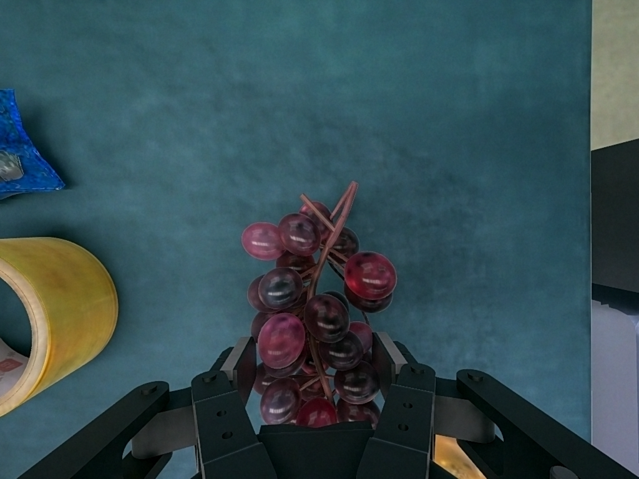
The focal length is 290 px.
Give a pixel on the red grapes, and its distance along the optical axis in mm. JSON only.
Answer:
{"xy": [302, 234], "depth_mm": 122}

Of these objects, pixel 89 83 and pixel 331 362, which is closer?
pixel 331 362

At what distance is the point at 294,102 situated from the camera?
0.189 meters

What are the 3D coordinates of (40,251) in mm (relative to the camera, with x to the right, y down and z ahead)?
(-154, 7, 158)

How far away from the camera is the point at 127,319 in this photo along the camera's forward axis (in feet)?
0.633

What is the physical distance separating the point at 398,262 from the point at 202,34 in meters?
0.197

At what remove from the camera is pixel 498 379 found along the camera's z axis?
0.674 feet

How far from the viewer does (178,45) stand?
18.5 centimetres

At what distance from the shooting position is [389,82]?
19.1 cm

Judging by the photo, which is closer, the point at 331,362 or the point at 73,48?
the point at 331,362

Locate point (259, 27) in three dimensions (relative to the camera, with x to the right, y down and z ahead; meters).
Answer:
(-0.039, -0.137, 0.186)

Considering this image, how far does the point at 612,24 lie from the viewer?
945mm

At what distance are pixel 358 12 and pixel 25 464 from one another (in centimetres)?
37.6

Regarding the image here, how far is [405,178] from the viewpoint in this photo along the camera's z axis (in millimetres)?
195

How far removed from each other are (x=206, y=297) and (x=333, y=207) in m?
0.105

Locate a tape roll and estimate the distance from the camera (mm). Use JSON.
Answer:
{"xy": [55, 280], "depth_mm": 151}

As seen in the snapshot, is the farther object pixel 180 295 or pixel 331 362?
pixel 180 295

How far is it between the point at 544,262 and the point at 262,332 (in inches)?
7.96

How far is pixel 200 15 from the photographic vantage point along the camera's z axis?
0.604 ft
